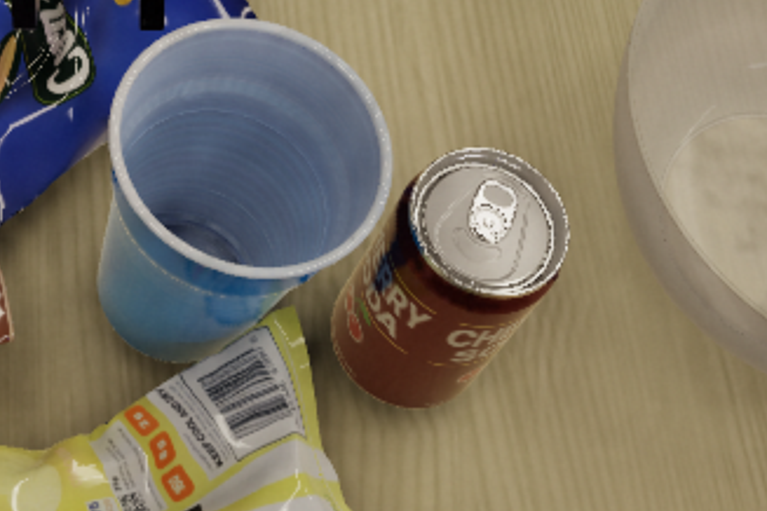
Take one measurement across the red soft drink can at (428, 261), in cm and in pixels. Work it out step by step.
Real size ~ 5.6 cm
Edge pixels: (382, 223), (513, 333)
Size in pixels = sqrt((513 - 382)**2 + (333 - 223)**2) = 171 px
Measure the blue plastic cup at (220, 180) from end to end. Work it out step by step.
Real size ~ 8.8 cm
Edge pixels: (131, 63), (299, 285)
Size in pixels = sqrt((299 - 131)**2 + (285 - 63)**2) = 278 px
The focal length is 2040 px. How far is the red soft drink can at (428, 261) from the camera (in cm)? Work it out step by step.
Depth = focal length * real size / size in pixels = 2040 * 5.6 / 171 = 66.8 cm
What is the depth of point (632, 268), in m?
0.79
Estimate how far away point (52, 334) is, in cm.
73.0
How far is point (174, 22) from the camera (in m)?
0.77
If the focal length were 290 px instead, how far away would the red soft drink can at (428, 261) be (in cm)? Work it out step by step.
Depth = focal length * real size / size in pixels = 290 * 5.6 / 171 = 9.5 cm
